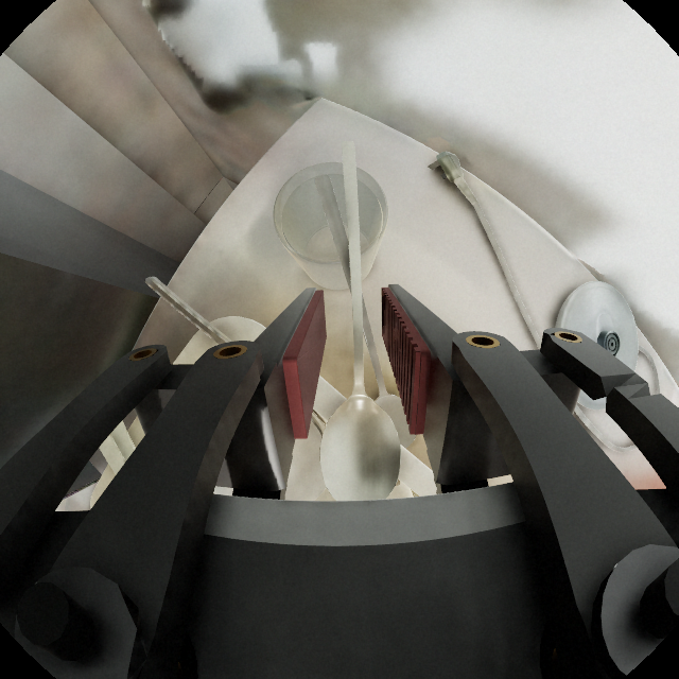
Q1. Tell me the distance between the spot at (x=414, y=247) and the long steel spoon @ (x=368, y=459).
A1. Around 21.1 centimetres, point to point.

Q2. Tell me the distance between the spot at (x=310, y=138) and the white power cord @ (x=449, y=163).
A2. Around 16.3 centimetres, point to point.

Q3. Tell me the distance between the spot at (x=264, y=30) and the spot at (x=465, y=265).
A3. Around 36.8 centimetres, point to point.

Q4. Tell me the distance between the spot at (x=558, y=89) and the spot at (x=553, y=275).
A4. Around 20.9 centimetres, point to point.

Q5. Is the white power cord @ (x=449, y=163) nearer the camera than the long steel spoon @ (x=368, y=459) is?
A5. no

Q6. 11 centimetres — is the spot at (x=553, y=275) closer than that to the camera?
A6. no

